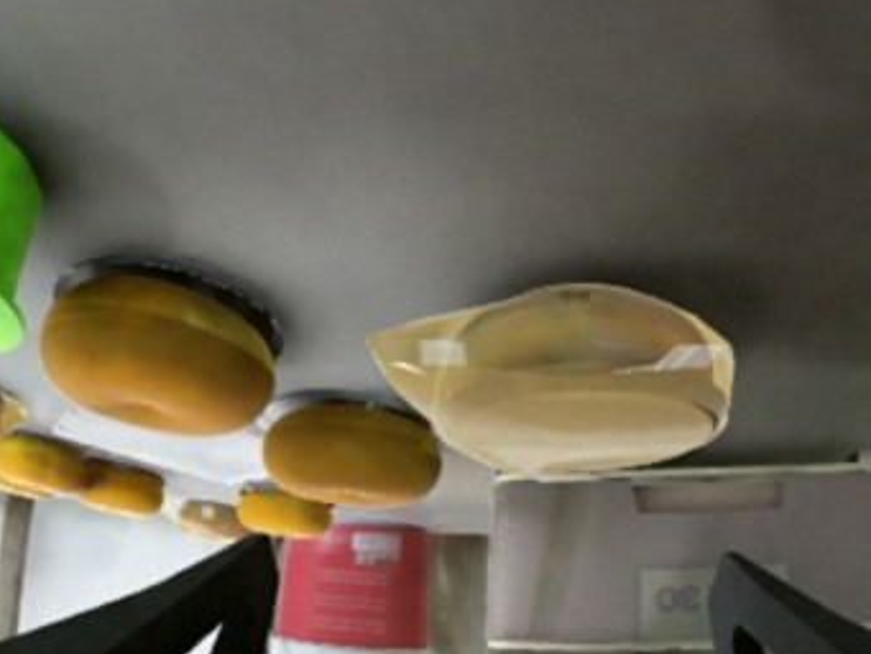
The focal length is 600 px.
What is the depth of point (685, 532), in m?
0.310
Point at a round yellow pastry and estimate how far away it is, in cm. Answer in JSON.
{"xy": [320, 427], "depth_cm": 24.6}
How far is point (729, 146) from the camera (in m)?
0.113
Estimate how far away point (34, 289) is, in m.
0.171
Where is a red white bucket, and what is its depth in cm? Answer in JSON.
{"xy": [346, 639], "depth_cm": 52.3}
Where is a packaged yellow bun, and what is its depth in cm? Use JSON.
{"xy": [657, 389], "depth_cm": 14.2}
